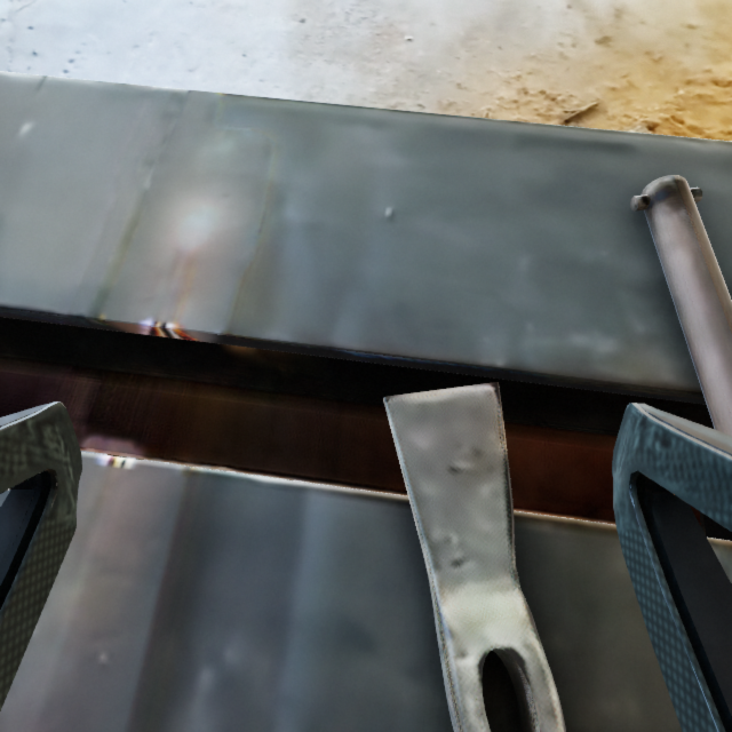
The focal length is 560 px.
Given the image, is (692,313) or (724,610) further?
(692,313)

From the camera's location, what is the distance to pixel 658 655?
3.23 inches

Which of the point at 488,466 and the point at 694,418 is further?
the point at 694,418

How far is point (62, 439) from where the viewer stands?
0.313 feet

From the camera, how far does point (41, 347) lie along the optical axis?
45.3 cm

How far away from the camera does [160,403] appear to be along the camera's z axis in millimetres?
466

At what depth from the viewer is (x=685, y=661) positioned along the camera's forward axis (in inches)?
2.97

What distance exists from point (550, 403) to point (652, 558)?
0.341m

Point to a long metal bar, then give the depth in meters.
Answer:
[668,200], 0.239 meters

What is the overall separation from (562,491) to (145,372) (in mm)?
350

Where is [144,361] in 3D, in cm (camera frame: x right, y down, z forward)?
(-17.7, -0.3, 45.0)

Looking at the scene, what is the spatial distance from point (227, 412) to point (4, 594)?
385 millimetres

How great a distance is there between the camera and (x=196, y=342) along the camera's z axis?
1.322 ft

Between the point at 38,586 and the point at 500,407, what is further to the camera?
the point at 500,407

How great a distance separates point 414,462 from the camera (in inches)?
7.62

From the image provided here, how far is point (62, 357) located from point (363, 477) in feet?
0.881

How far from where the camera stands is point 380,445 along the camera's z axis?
449 mm

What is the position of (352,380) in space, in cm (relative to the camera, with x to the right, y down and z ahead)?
(-1.0, 1.1, 42.5)
